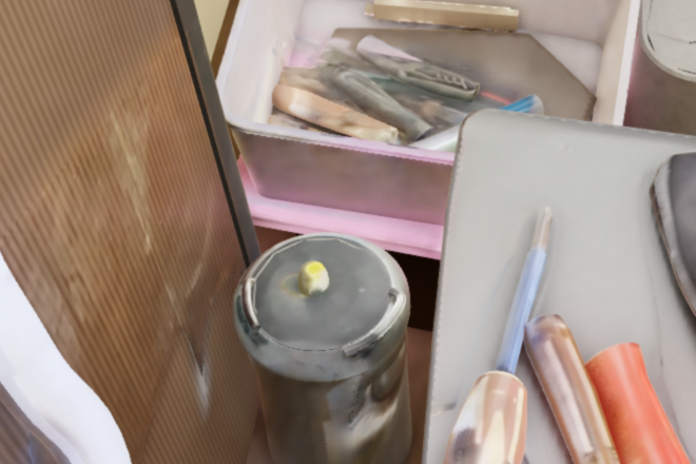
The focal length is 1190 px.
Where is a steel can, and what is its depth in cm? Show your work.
Position in the image: (313, 403)
Endpoints: (253, 367), (407, 364)
Span in pixels = √((407 − 253)² + (367 − 364)²) = 154 px
Real span ≈ 11.6 cm
Depth = focal length × real span ÷ span in pixels = 1190 × 11.6 ÷ 154 = 89.6 cm
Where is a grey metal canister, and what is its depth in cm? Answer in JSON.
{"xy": [321, 316], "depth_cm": 82.5}
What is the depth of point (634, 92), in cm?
100.9
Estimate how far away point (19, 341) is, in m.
0.466
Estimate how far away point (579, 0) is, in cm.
104.6
